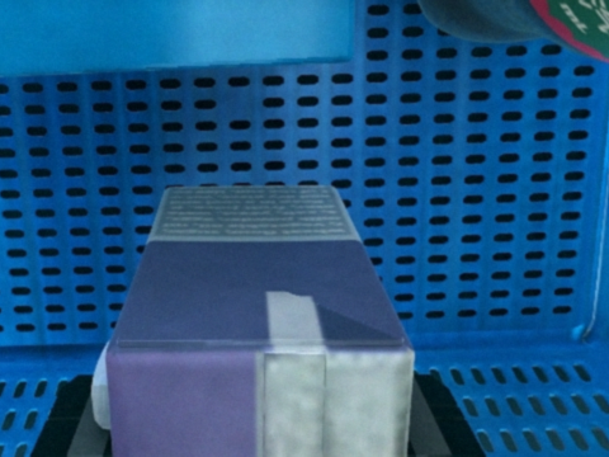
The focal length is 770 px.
I need to line up with the blue basket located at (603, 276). How far sideways (m)?
Right 0.135 metres
How far forward is the blue basket, measured from the fingertips along where the gripper points (m)?
Roughly 0.146 metres
